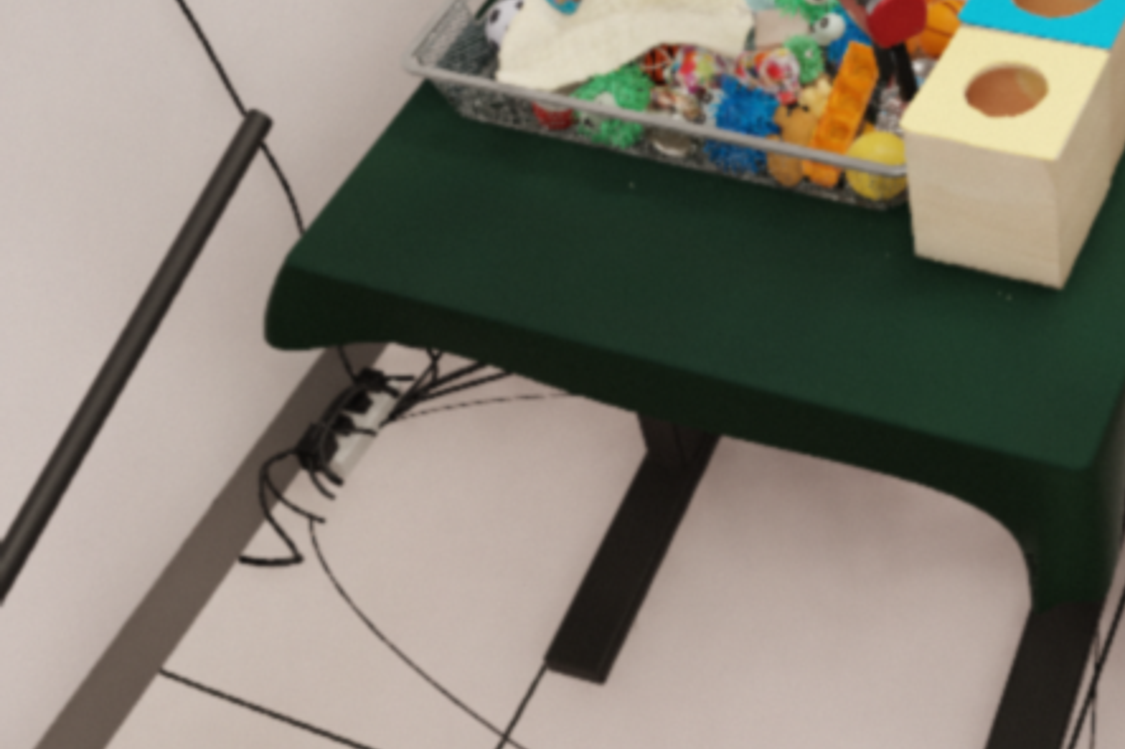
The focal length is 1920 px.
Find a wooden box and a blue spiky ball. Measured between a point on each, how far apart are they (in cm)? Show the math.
Wooden box: pixel (1001, 201), depth ≈ 153.1 cm
Blue spiky ball: pixel (747, 115), depth ≈ 167.9 cm
Difference across the image ≈ 21.1 cm
Depth difference = 167.9 − 153.1 = 14.8 cm
Straight-line distance = √(difference across the image² + depth difference²) = √(21.1² + 14.8²) = 25.8 cm
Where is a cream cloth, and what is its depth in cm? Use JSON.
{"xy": [567, 52], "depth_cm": 177.4}
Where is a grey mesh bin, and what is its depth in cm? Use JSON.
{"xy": [867, 166], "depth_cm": 160.3}
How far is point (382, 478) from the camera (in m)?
2.531
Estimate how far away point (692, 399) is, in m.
1.608
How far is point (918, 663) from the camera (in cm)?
220.3
